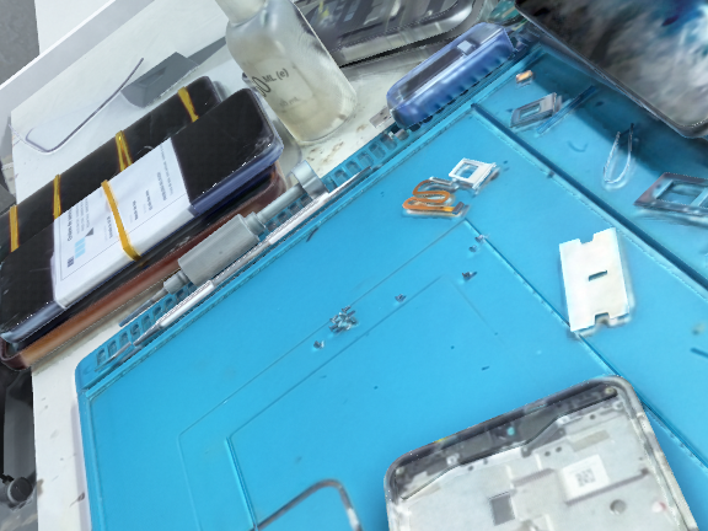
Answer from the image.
* **the long grey card tray near x=658, y=184 z distance from camera (mm):** 304
* **far object the razor blade near x=593, y=258 vs the translucent bottle near x=289, y=49:** translucent bottle
* **dist the translucent bottle near x=289, y=49 to the razor blade near x=593, y=258 (mm):** 197
